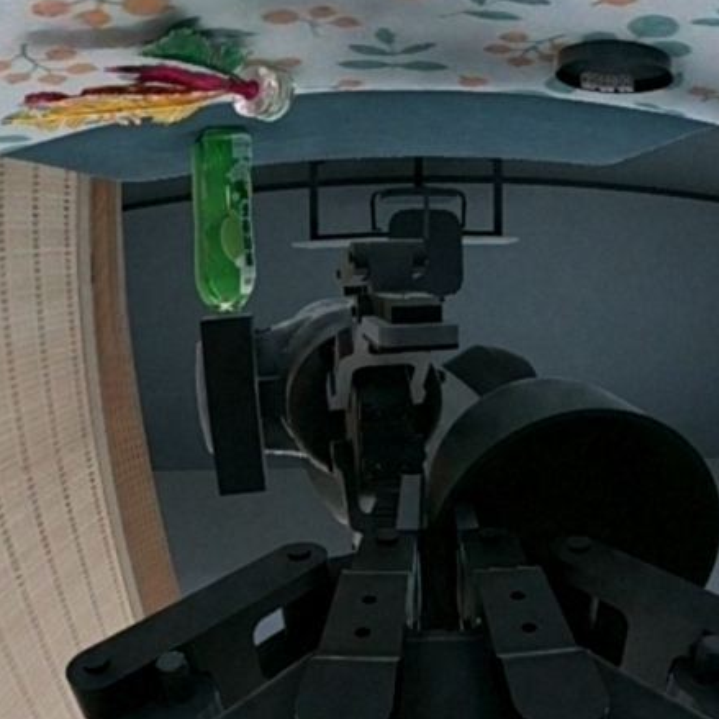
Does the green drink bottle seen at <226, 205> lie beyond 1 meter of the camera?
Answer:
No.
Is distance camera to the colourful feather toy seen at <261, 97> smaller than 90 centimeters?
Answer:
Yes.
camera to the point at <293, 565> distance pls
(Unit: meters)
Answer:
0.108 meters.
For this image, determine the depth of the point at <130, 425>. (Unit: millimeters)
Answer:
896 millimeters.
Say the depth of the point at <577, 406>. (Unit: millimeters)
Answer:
119 millimeters.
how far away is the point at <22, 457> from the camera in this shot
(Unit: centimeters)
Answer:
65.3 centimeters.
